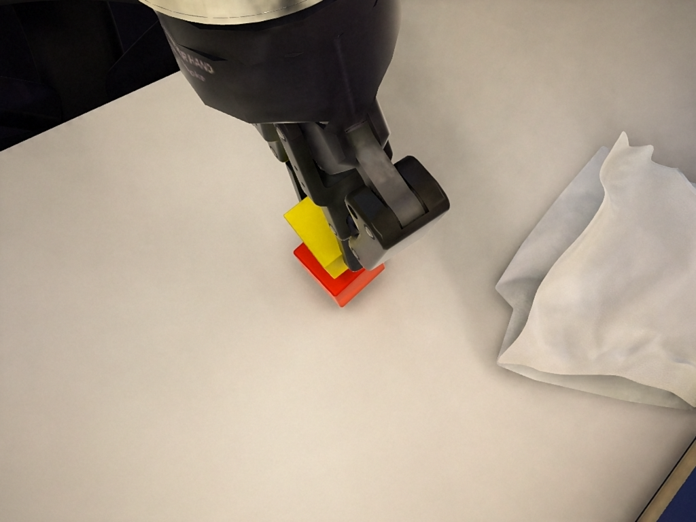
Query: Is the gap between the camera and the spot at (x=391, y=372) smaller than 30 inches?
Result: Yes.
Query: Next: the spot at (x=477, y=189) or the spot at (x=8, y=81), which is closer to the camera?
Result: The spot at (x=477, y=189) is nearer the lens.
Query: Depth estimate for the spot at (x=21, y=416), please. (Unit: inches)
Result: Maybe 19.7 inches.
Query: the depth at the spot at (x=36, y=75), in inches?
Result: Estimated at 53.8 inches.
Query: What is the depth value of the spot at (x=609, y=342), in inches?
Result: I'd say 17.7 inches.
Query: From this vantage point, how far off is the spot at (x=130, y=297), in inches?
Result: Depth: 20.0 inches.
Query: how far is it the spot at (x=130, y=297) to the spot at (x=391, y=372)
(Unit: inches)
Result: It comes to 5.3 inches.
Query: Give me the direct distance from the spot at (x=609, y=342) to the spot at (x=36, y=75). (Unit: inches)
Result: They're about 43.2 inches apart.
